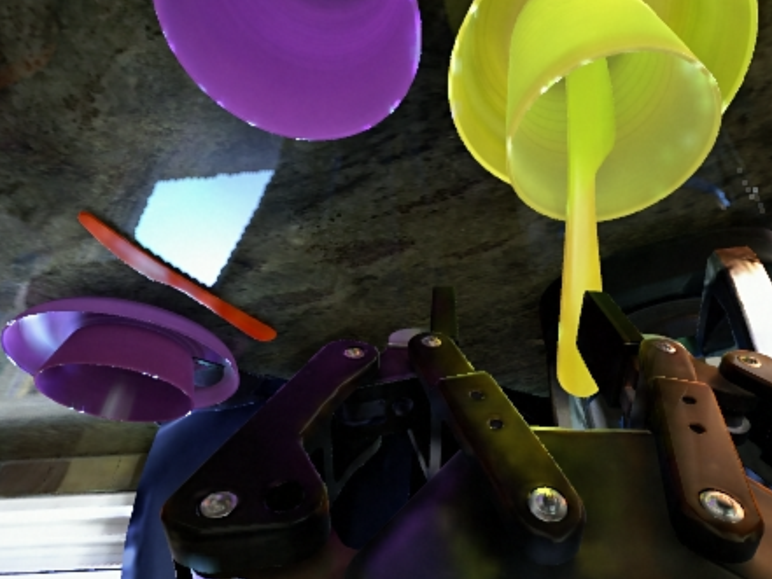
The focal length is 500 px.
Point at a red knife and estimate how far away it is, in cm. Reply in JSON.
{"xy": [121, 245], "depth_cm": 34.3}
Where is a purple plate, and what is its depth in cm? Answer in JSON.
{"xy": [27, 348], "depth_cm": 43.7}
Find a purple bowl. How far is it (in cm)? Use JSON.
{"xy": [77, 376], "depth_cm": 45.1}
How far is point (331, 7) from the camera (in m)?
0.216
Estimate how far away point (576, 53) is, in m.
0.162
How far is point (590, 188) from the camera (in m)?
0.211
